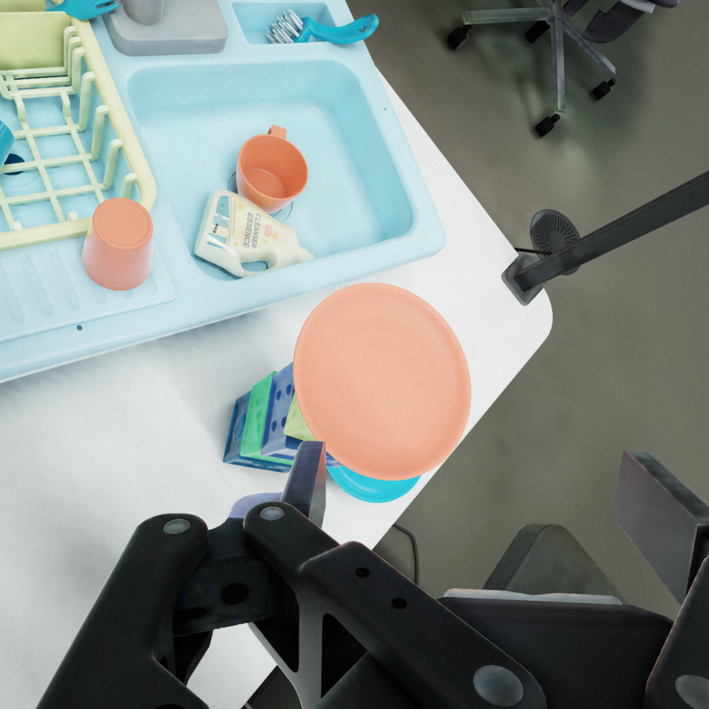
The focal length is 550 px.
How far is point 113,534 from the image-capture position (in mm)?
394

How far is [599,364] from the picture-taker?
1631mm

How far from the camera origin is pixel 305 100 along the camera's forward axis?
50.7 cm

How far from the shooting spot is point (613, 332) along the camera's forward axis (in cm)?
169.2

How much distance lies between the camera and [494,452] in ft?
4.538

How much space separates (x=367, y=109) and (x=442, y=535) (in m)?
1.025

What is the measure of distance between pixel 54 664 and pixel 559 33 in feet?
6.468

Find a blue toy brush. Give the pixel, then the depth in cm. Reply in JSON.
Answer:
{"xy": [322, 32], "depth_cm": 46.7}

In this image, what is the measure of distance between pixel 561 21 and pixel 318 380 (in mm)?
1894

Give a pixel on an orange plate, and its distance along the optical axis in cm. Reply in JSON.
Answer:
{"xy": [348, 351], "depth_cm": 26.8}

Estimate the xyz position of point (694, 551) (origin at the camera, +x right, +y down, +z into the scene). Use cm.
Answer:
(7.4, 4.3, 12.0)

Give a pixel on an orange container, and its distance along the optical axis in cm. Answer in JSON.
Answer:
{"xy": [273, 178], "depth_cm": 47.7}

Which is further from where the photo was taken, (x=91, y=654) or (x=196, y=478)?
(x=196, y=478)

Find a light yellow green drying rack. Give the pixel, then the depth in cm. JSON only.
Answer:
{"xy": [2, 21], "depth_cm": 34.8}

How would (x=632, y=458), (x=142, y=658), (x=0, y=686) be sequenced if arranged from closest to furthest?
(x=142, y=658)
(x=632, y=458)
(x=0, y=686)

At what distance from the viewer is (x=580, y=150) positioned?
1838 mm

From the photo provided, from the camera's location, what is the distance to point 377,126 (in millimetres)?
473

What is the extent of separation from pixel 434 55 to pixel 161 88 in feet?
4.772

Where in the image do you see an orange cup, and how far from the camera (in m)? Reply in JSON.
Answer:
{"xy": [109, 266], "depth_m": 0.311}

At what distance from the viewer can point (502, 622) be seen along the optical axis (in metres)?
0.087

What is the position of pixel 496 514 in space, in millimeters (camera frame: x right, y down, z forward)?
(346, 391, 1341)

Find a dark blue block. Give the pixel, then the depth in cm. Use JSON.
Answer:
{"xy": [233, 457], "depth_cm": 40.7}

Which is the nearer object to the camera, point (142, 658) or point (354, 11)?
point (142, 658)
